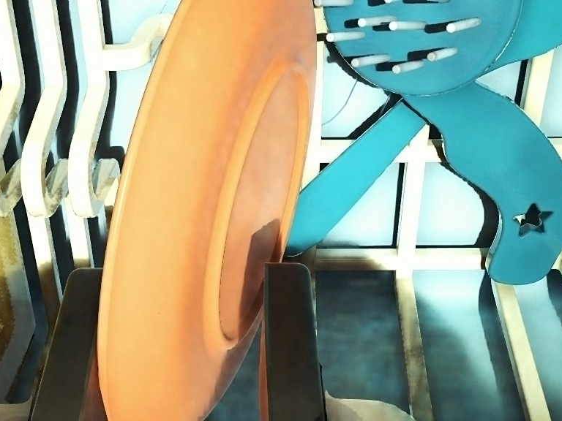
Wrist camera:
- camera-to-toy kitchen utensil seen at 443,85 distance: 17 centimetres
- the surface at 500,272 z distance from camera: 21 centimetres
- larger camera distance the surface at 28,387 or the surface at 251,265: the surface at 28,387
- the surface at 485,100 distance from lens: 19 centimetres
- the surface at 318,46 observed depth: 19 centimetres
